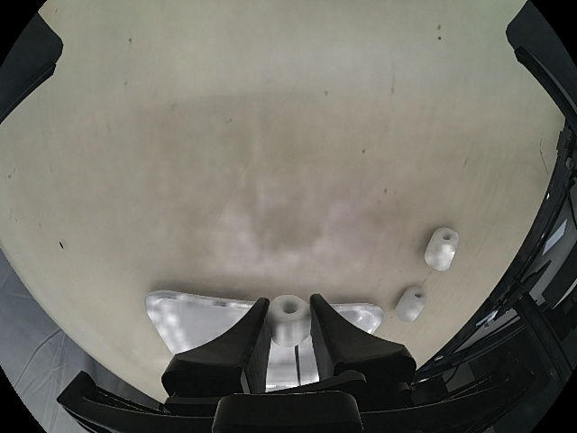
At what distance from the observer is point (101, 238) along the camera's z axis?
0.393 feet

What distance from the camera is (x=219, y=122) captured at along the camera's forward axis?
0.090 m

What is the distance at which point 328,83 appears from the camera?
8.4 centimetres

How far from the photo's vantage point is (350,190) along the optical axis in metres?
0.112

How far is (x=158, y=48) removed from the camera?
0.068 meters

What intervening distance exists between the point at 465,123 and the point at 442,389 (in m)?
0.561

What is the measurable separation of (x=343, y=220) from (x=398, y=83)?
0.078m

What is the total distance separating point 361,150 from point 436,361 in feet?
1.853

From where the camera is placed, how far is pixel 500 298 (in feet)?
0.861

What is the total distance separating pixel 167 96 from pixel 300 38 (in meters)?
0.064

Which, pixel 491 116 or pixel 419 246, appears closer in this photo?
pixel 491 116

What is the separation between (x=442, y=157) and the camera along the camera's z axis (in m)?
0.103

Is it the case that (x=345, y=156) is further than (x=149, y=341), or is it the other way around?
(x=149, y=341)

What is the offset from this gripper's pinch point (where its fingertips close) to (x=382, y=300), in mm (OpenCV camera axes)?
(78, 19, 51)

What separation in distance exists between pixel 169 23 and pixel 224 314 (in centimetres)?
18.7

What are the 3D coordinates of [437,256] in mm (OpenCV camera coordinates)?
(96, 26, 120)

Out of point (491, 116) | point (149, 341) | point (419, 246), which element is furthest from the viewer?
point (149, 341)

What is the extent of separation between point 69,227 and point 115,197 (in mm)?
70

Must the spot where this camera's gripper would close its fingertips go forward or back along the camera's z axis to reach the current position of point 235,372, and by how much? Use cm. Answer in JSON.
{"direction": "back", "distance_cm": 7.1}

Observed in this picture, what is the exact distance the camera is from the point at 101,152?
90mm

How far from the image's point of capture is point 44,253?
126 mm

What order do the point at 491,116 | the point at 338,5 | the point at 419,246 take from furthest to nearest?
the point at 419,246 > the point at 491,116 > the point at 338,5

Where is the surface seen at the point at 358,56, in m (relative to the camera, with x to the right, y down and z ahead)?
(0.030, -0.070, 0.077)

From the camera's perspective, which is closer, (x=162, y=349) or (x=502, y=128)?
(x=502, y=128)

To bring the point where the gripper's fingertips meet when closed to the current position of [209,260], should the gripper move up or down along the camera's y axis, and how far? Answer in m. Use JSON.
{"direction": "up", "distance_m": 0.024}

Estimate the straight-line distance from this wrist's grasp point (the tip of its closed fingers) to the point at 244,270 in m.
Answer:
0.040

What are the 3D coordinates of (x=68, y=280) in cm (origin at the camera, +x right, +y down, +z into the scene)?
(-23.3, 6.8, 14.6)
